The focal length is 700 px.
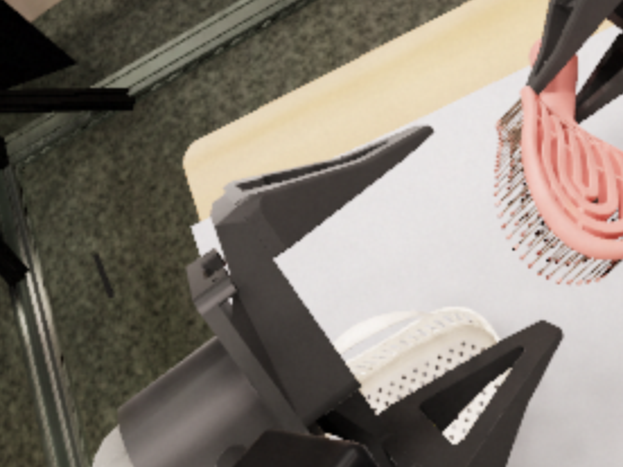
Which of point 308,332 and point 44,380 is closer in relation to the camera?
point 308,332

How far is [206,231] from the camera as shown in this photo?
2.376ft

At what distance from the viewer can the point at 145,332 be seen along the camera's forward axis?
1.50 m

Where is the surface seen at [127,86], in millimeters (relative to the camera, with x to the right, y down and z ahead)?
(-431, -344, 1596)

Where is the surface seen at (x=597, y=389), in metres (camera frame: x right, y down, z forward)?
(0.228, 0.123, 0.583)

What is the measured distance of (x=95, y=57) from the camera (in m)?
1.70

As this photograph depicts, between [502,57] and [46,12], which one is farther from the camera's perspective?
[46,12]

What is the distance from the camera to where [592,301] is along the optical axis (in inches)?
23.47

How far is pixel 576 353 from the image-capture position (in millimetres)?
593

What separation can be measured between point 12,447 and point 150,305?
1.408ft

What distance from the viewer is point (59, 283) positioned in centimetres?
159.2

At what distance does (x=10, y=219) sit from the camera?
1.62m

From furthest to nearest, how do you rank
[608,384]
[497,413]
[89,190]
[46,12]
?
[46,12] → [89,190] → [608,384] → [497,413]

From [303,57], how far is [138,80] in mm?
396

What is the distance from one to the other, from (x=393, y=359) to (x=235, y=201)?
17.40 inches

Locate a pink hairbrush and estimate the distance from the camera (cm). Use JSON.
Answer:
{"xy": [558, 170], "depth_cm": 30.6}

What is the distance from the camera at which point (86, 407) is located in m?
1.50

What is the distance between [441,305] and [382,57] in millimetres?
268
